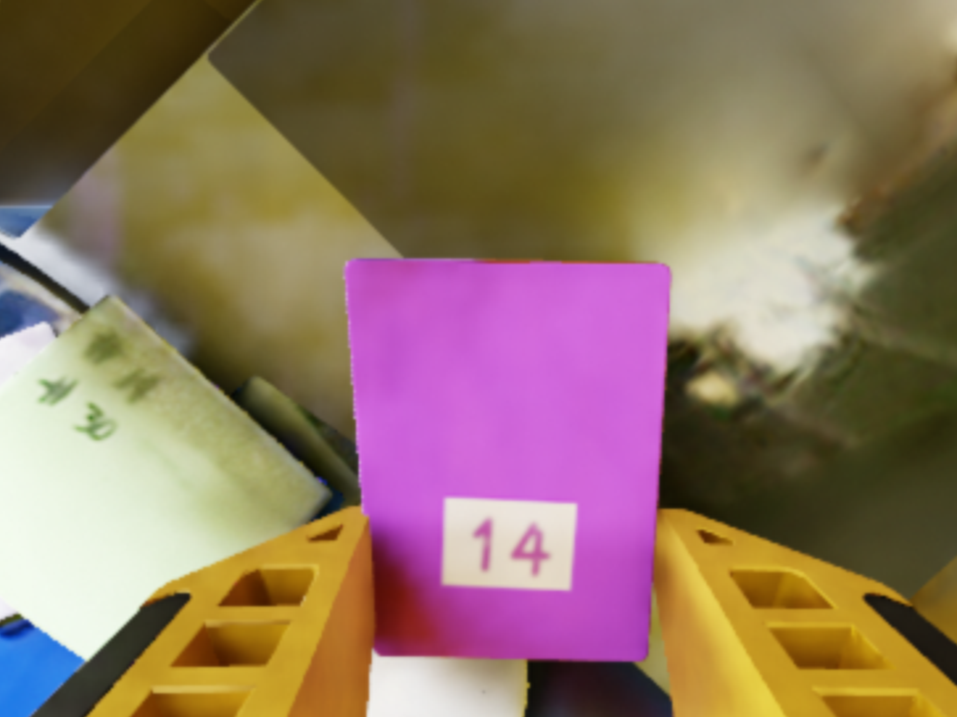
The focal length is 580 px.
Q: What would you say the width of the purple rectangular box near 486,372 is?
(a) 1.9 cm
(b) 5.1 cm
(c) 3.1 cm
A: (b)
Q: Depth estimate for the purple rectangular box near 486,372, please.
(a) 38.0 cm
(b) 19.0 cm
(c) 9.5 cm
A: (c)
